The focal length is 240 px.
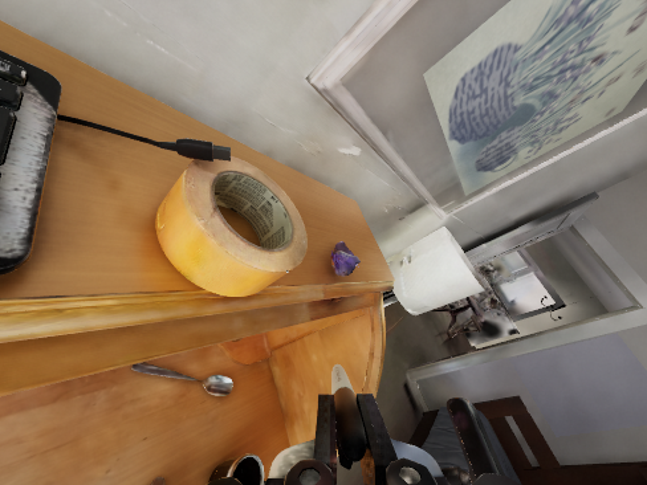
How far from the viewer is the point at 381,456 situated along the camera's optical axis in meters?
0.07

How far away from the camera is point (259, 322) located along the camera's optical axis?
0.870 ft

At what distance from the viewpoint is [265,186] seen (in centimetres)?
23.3

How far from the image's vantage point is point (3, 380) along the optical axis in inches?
5.10

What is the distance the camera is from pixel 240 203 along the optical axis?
0.24m

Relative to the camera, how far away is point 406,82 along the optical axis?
367 mm

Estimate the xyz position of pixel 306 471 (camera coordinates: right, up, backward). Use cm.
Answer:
(-0.4, -5.8, -6.0)

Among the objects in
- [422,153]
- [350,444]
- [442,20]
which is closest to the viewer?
[350,444]

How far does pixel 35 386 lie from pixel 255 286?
132 mm

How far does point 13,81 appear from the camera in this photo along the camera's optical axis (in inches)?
5.34

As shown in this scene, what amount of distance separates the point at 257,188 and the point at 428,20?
303mm

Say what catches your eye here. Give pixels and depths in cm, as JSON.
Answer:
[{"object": "purple packaging", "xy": [346, 264], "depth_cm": 32.2}, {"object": "tape roll", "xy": [224, 273], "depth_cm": 17.1}, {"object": "metal spoon", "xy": [216, 387], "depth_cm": 53.5}]

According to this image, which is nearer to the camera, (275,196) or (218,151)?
(218,151)

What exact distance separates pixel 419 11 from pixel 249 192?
0.30 meters

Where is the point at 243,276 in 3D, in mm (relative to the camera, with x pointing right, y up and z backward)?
(-59, -24, -175)

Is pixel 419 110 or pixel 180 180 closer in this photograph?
pixel 180 180

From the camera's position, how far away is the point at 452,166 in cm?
65.2

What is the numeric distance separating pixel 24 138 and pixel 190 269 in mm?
107
